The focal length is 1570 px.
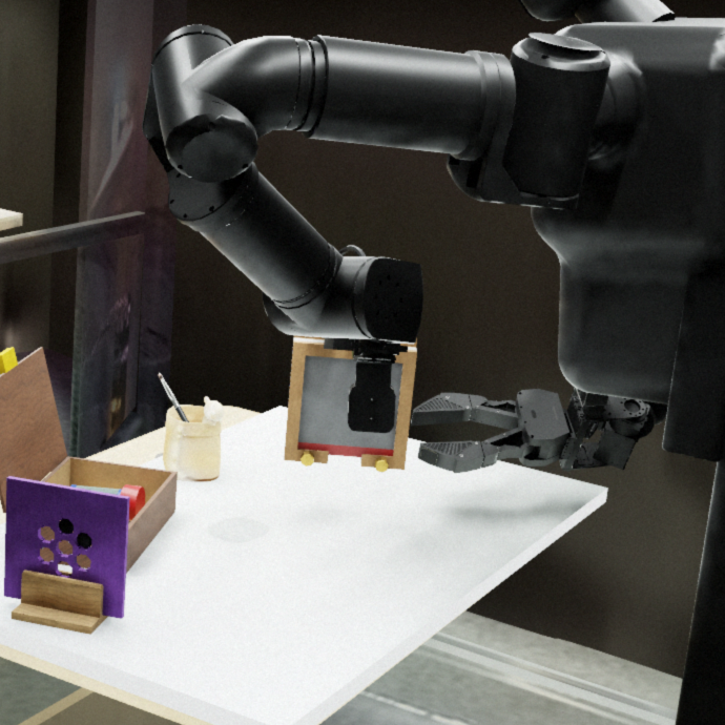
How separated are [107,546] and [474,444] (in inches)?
22.13

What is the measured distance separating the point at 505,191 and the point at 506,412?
636mm

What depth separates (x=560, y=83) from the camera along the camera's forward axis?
4.363 feet

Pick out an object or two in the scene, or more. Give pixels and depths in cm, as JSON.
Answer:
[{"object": "rack", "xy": [75, 614], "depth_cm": 152.4}, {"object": "tan container", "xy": [197, 460], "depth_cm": 192.5}, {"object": "wooden-framed board", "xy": [292, 454], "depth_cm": 185.6}]

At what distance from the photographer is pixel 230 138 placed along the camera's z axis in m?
1.262

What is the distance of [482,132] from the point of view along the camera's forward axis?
1322 mm

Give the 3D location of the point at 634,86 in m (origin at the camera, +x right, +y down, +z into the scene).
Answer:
(0.246, -0.250, 1.436)

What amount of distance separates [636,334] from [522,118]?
0.294 meters

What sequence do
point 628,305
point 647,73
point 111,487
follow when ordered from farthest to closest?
1. point 111,487
2. point 628,305
3. point 647,73

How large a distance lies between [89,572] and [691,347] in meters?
0.620

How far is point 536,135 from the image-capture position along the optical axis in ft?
4.417

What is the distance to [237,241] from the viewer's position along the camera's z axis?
4.499ft

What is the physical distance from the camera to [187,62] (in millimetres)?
1296

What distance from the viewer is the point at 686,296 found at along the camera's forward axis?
1.502 m

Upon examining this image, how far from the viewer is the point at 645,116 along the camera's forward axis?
144.4 cm

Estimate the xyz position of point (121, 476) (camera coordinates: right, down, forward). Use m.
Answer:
(-0.282, 0.133, 1.824)

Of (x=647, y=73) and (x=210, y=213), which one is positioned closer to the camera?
(x=210, y=213)
